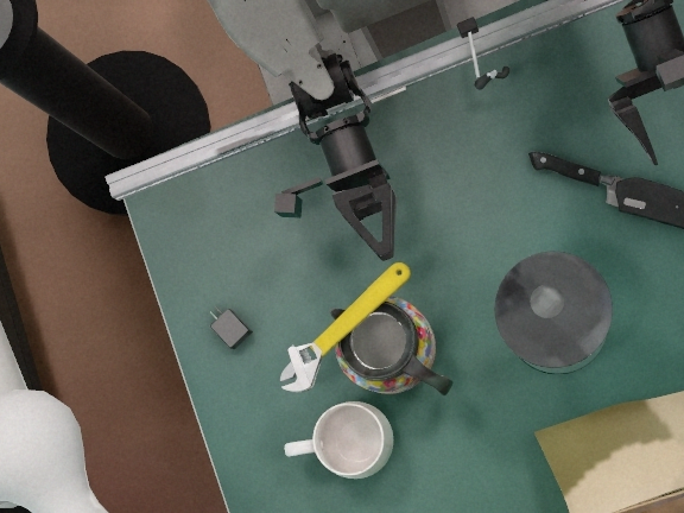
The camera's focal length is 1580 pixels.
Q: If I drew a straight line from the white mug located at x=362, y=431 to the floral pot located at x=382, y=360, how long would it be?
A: roughly 0.09 m
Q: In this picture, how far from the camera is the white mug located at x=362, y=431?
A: roughly 1.95 m
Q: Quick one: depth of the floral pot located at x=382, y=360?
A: roughly 1.95 m
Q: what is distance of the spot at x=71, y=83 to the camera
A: roughly 2.38 m
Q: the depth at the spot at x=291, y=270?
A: roughly 2.00 m
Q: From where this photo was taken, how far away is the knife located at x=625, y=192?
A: roughly 1.93 m
